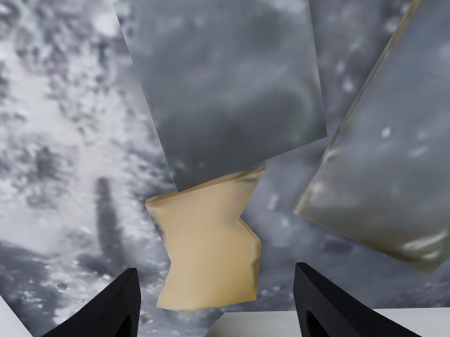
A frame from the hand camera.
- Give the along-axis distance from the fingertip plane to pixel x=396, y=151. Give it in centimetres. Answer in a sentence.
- The forward offset of pixel x=396, y=151 from the gripper's fingertips along the gripper's axis is 0.7 cm.
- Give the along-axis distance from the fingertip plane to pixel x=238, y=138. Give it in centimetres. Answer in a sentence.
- The forward offset of pixel x=238, y=138 from the gripper's fingertips along the gripper's axis is 0.7 cm.
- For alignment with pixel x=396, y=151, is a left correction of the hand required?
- no
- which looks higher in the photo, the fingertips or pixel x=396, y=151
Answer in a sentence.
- In the photo, pixel x=396, y=151 appears higher than the fingertips.
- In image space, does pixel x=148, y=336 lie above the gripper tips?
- No.
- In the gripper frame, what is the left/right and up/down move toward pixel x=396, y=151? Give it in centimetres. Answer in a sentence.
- The sideways and vertical offset from the gripper's axis to pixel x=396, y=151 is 5.5 cm right and 4.4 cm up.
